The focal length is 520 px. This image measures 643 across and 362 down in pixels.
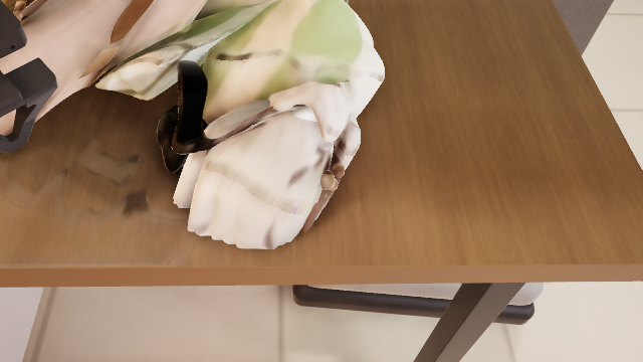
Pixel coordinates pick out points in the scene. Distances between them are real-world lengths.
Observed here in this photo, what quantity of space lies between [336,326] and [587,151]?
776mm

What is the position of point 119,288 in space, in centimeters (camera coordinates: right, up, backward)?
(-42.9, -22.7, -110.5)

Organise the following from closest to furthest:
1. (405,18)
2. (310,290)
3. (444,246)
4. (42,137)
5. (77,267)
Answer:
(77,267) → (444,246) → (42,137) → (405,18) → (310,290)

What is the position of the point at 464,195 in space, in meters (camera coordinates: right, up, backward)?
(0.102, -0.010, -0.370)

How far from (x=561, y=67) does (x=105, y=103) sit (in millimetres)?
386

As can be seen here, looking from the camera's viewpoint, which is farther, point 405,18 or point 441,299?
point 441,299

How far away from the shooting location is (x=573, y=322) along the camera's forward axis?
44.31 inches

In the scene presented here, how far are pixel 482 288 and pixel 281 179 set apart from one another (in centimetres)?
27.3

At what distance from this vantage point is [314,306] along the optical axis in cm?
104.5

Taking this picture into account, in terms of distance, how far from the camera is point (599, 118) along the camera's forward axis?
427 mm

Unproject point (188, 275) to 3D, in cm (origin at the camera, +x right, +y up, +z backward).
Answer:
(-8.4, -5.9, -33.0)

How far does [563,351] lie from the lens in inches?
42.70

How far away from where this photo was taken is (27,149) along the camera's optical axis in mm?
369

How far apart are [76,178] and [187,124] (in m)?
0.091

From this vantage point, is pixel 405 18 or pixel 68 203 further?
pixel 405 18

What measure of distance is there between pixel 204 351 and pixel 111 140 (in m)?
0.758

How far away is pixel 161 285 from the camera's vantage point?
339mm

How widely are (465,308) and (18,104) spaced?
0.449 metres

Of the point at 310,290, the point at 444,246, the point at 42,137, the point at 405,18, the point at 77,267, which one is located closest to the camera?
the point at 77,267

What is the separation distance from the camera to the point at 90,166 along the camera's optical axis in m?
0.364

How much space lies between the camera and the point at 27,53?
1.207 feet

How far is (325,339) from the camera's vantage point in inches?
42.01

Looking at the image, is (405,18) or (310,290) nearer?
(405,18)
